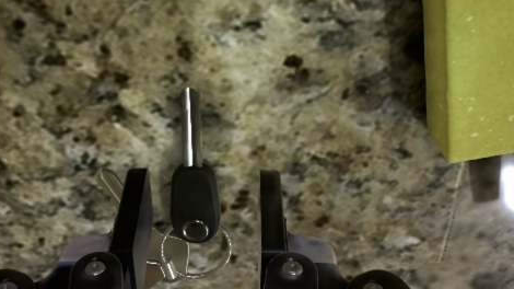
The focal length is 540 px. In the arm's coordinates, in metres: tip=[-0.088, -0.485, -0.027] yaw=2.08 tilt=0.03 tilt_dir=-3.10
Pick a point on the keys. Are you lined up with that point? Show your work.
Keys: at (165, 246)
Where the gripper would land: (205, 172)
Error right in the image: about -0.015 m
Error up in the image: about -0.035 m
Image right, in the arm's axes = (cos(yaw), sin(yaw)) = (cos(2.08), sin(2.08)) = (-0.487, 0.873)
Image up, in the arm's axes = (-sin(yaw), cos(yaw)) = (-0.873, -0.487)
Move = error right * image right + error up * image up = -0.015 * (-0.487, 0.873) + (-0.035) * (-0.873, -0.487) = (0.038, 0.004) m
New position = tip + move = (-0.088, -0.485) + (0.038, 0.004) = (-0.050, -0.481) m
Length of the move = sqrt(0.038^2 + 0.004^2) = 0.038 m
Lined up (within 0.02 m)? 0.038 >= 0.02, so no
